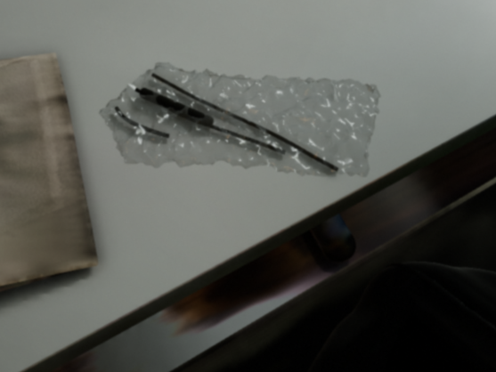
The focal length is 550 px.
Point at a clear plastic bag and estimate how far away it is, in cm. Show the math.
Location: (294, 140)
Edges: (99, 109), (372, 133)
Span in the image = sqrt((372 - 99)**2 + (133 - 109)**2) = 274 px
Real span ~ 19.2 cm
Depth = focal length * real span / span in the image = 550 * 19.2 / 274 = 38.5 cm
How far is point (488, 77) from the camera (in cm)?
41.0
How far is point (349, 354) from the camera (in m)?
0.38
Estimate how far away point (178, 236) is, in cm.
35.0
